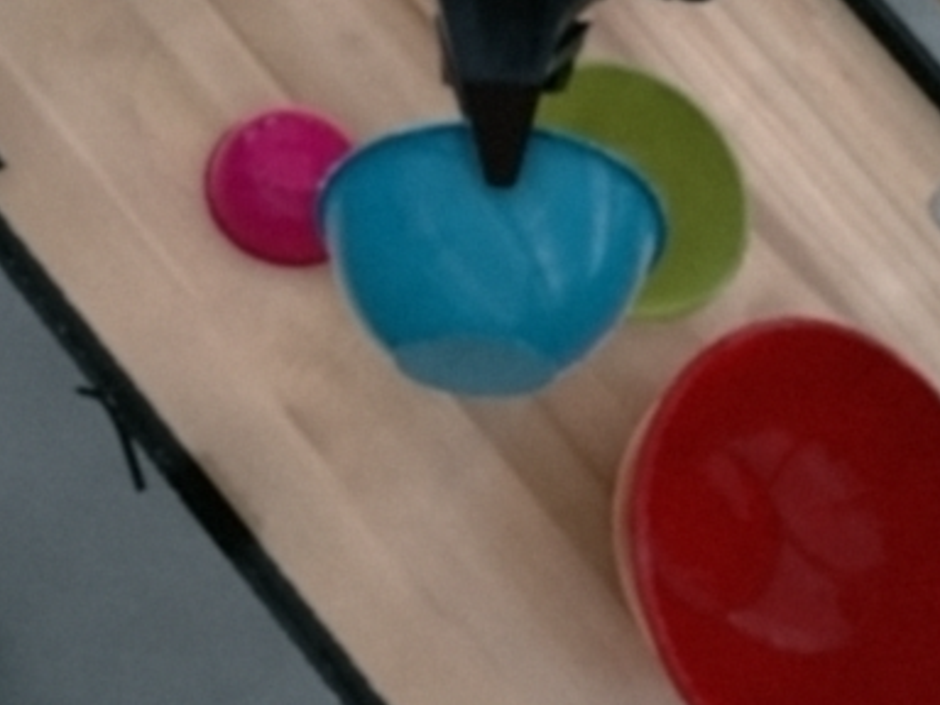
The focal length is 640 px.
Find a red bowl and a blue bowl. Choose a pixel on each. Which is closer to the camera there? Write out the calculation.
Red bowl: at (794, 596), depth ~ 44.5 cm
Blue bowl: at (468, 270), depth ~ 22.7 cm
Depths: 22.7 < 44.5
Closer to the camera: blue bowl
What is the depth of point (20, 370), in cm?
115.3
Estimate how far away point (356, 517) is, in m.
0.399
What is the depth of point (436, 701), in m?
0.384
